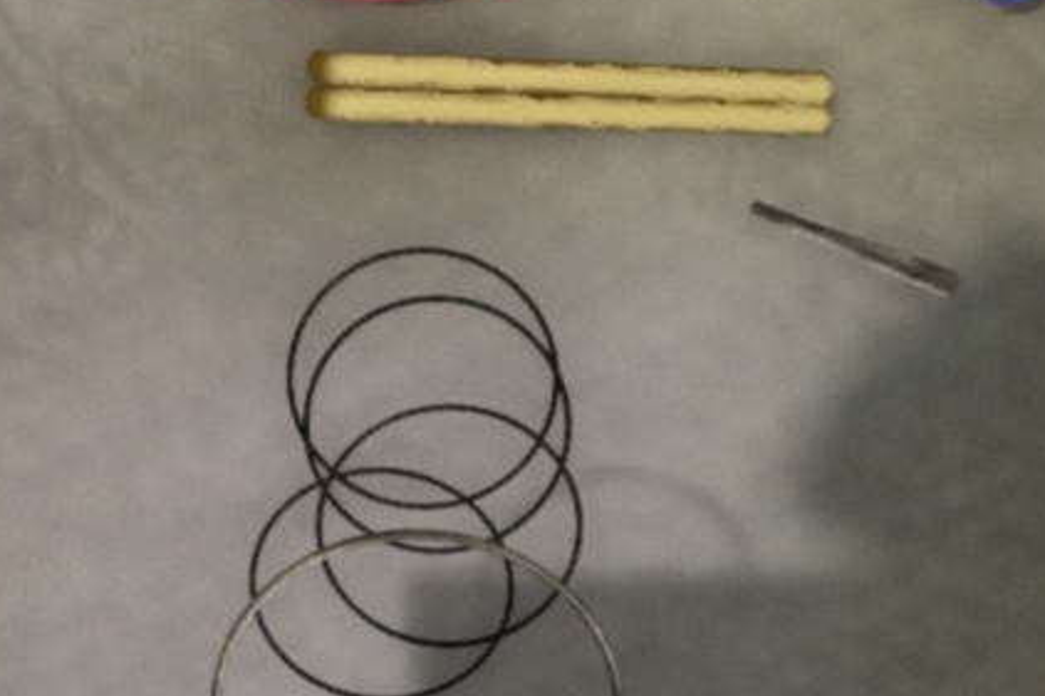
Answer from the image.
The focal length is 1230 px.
How long is the yellow sticks seen at (731,87)?
(A) 56 mm (B) 188 mm (C) 31 mm (D) 103 mm
Answer:
(D) 103 mm
Ignore everything else; how wide is the yellow sticks seen at (731,87)?
Answer:
14 mm
Say how far the yellow sticks seen at (731,87) is from the small metal rod seen at (924,268).
(A) 8 mm (B) 15 mm (C) 58 mm (D) 30 mm
Answer:
(C) 58 mm
